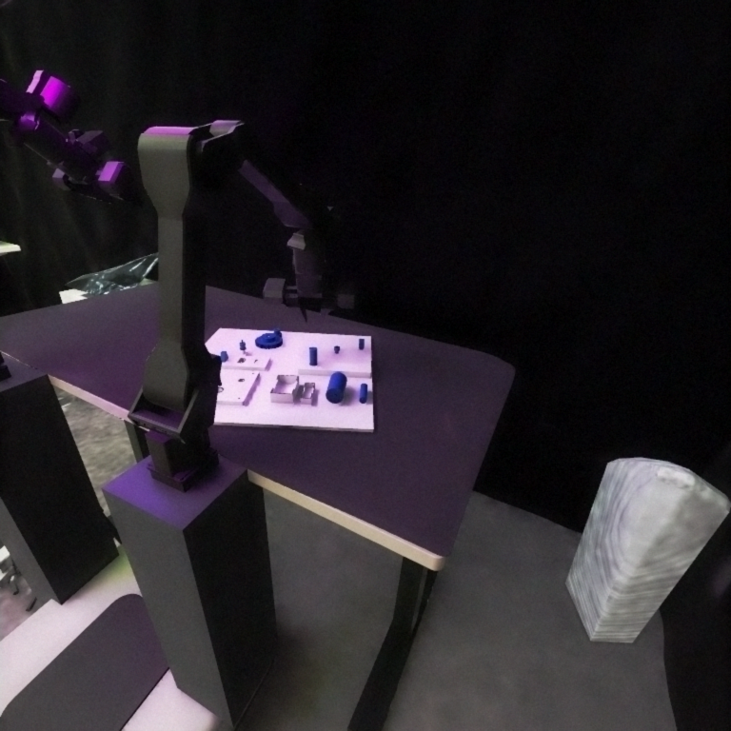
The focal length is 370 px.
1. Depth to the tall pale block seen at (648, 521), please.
827 mm
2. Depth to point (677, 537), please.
832 mm
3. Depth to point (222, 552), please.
508 mm
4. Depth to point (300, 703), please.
879 mm
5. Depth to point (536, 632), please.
1050 mm
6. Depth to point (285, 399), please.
644 mm
